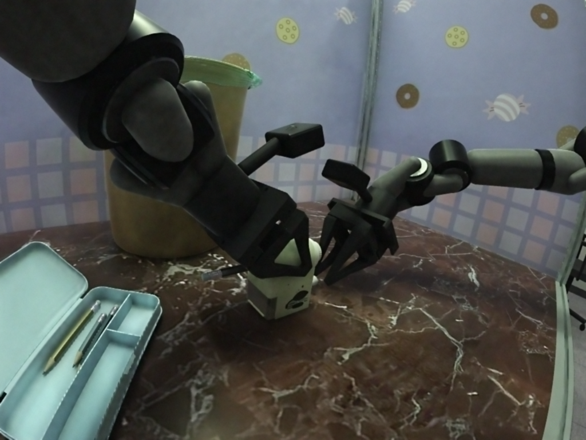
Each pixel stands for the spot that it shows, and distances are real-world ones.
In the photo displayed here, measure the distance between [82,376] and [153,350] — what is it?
73mm

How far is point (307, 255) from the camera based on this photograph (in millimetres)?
269

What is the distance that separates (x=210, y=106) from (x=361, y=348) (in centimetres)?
25.2

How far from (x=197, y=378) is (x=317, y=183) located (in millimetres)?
749

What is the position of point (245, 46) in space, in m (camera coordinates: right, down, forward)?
(-0.118, -0.432, 0.583)

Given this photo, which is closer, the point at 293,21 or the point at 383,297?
the point at 383,297

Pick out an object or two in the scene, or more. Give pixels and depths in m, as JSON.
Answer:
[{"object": "black pencil", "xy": [228, 272], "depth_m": 0.251}, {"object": "yellow writing utensil", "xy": [92, 310], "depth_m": 0.222}]

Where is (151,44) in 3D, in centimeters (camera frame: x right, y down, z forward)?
(-5.4, -6.7, 8.0)

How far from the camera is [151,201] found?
33.4 cm

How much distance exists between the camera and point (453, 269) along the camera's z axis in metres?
0.450

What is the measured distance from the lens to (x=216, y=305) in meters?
0.292

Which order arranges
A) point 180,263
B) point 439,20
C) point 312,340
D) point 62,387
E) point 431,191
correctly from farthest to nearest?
point 439,20 → point 180,263 → point 431,191 → point 312,340 → point 62,387

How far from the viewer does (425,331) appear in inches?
10.89

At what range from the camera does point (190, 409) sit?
159 mm

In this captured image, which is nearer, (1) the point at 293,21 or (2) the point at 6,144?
(2) the point at 6,144

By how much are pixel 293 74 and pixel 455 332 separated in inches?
28.20

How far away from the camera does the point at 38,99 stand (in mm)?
333

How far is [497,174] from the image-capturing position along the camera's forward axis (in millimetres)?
311
